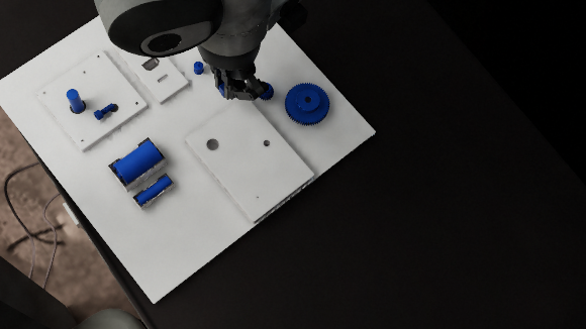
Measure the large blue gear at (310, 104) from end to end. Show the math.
Real size ≈ 6.1 cm
Edges: (284, 104), (329, 104)
Size in pixels = 329 - 284 = 45 px
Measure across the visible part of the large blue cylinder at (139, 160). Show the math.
Real size ≈ 6.1 cm
Edges: (118, 176), (156, 149)
Size in pixels = √((156 - 118)² + (176 - 149)²) = 47 px
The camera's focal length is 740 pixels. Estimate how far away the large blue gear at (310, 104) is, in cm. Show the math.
Depth = focal length · real size / size in pixels = 740 · 6.1 / 45 = 100.3 cm
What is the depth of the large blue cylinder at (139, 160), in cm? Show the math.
Depth = focal length · real size / size in pixels = 740 · 6.1 / 47 = 96.0 cm
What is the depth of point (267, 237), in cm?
98.8
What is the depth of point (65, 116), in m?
1.012
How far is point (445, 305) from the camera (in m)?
0.970
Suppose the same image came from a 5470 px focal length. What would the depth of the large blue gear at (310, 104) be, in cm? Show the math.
Depth = focal length · real size / size in pixels = 5470 · 6.1 / 45 = 741.5 cm
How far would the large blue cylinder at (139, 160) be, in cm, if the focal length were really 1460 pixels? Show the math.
Depth = focal length · real size / size in pixels = 1460 · 6.1 / 47 = 189.5 cm
